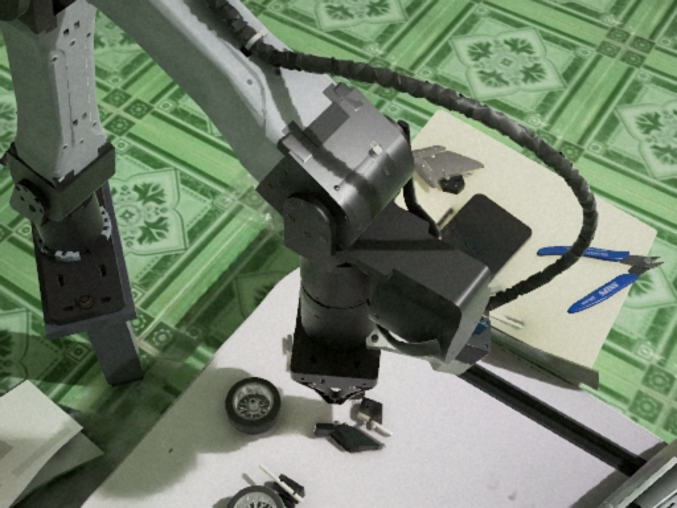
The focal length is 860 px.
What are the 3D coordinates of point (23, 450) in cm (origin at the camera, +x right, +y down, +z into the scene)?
(-35.7, 22.2, 97.8)

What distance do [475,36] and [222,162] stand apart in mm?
509

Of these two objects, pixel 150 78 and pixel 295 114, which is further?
pixel 150 78

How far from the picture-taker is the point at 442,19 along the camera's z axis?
59.70 inches

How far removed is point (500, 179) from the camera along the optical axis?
3.219 ft

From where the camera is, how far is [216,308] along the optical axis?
114.8 cm

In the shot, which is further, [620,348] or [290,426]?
[620,348]

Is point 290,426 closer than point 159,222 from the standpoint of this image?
Yes

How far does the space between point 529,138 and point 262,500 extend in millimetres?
398

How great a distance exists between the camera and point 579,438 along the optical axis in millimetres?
775

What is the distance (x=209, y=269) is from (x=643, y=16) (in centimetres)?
91.0

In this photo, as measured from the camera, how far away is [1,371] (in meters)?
1.087

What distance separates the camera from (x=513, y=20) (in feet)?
4.980

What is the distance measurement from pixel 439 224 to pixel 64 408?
51.2 centimetres

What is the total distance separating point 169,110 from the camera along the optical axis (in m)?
1.369

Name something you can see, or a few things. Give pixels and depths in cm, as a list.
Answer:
- blue handled flush cutters (618, 282): 89.4 cm
- grey panel assembly (443, 163): 98.1 cm
- loose wheel (263, 423): 74.7 cm

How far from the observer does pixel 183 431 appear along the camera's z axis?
30.02 inches

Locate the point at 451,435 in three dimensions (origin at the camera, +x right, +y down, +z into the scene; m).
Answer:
(0.100, 0.161, 0.765)
